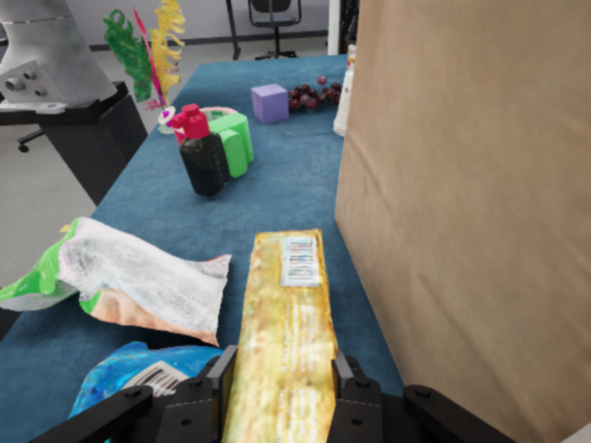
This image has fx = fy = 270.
Q: How long would the black bottle located at column 204, row 154 be if I held it up to a ruler?
Options: 5.1 cm | 7.3 cm
A: 7.3 cm
Q: closer to camera: the colourful feather ornament located at column 120, row 43 or the purple cube located at column 277, row 110?
Options: the purple cube | the colourful feather ornament
A: the colourful feather ornament
Q: open gripper how much for the black bottle located at column 204, row 154?
Options: 0.6 cm | 2.5 cm | 5.1 cm | 1.2 cm
A: 5.1 cm
Q: Looking at the picture, what's the actual width of the purple cube located at column 277, row 110?
Options: 14.1 cm | 6.7 cm
A: 6.7 cm
Q: Tell which is farther away: the black bottle located at column 204, row 154 or the green toy block located at column 241, row 149.
Options: the green toy block | the black bottle
A: the green toy block
